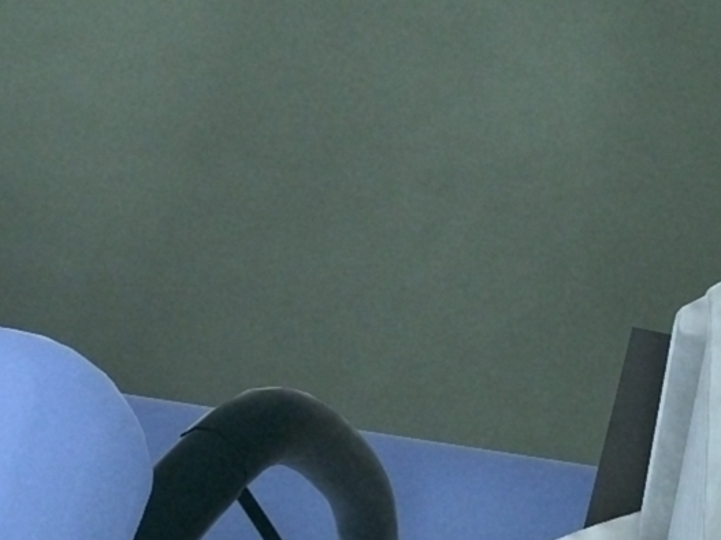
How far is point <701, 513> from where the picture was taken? roughly 30.3 centimetres
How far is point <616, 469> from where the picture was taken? roughly 39.2 centimetres
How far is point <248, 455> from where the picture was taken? roughly 42.4 centimetres
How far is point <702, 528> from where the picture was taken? roughly 29.9 centimetres
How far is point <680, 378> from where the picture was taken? roughly 32.6 centimetres
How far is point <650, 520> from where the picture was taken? roughly 36.6 centimetres
